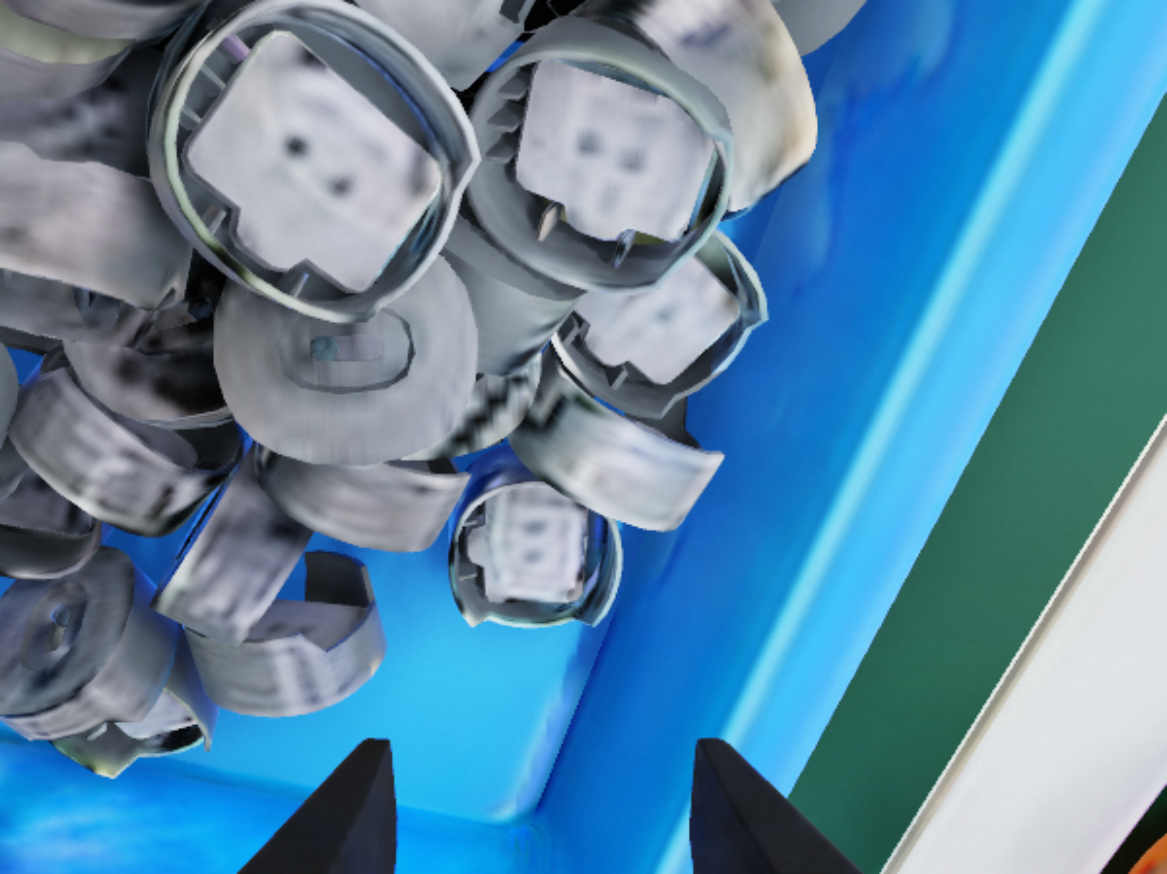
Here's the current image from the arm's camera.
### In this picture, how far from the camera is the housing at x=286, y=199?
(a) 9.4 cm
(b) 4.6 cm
(a)

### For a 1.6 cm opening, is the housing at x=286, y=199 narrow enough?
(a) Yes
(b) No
(b)

